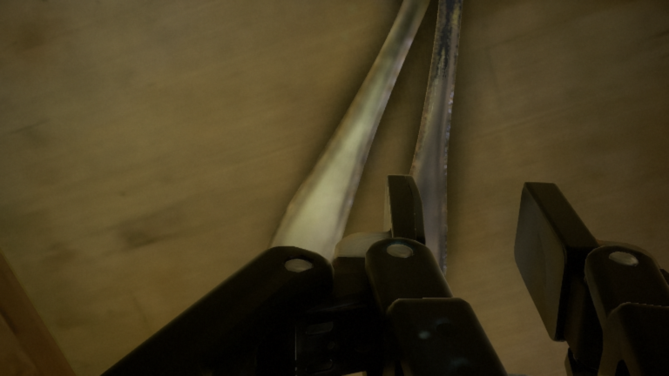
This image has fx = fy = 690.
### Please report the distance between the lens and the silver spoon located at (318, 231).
241 millimetres

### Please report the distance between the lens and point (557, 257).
138 millimetres

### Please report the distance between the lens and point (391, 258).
121 millimetres

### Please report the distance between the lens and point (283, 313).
110 millimetres

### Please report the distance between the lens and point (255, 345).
104 millimetres

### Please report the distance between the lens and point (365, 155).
226 millimetres

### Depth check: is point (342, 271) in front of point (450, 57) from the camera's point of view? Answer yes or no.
yes

